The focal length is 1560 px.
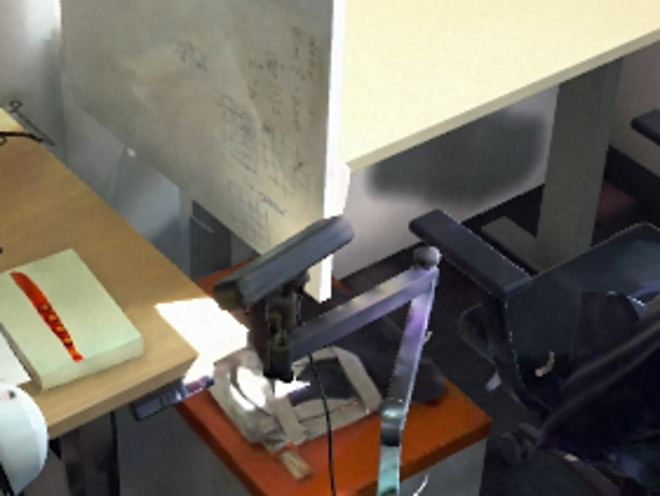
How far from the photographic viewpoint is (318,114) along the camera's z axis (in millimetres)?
2151

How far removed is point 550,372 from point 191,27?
808 mm

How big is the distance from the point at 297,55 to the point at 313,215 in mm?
248

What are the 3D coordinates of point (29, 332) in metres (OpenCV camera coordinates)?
(-0.425, 0.119, 2.190)

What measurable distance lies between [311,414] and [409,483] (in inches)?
7.37

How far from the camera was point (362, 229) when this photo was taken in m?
3.59

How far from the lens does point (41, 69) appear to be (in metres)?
2.76

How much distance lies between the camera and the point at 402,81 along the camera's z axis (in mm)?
2588

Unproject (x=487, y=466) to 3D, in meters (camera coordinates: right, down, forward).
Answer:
(0.318, 0.442, 3.178)

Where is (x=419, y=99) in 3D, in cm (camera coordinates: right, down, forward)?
(14.4, -24.0, 254.4)

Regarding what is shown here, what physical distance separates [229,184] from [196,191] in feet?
0.36

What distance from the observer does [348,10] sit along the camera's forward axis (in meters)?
2.76

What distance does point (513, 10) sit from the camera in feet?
9.12

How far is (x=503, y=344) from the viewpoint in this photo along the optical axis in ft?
8.29

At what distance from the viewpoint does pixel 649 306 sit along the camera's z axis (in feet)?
8.05

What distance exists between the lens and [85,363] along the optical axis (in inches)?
84.81
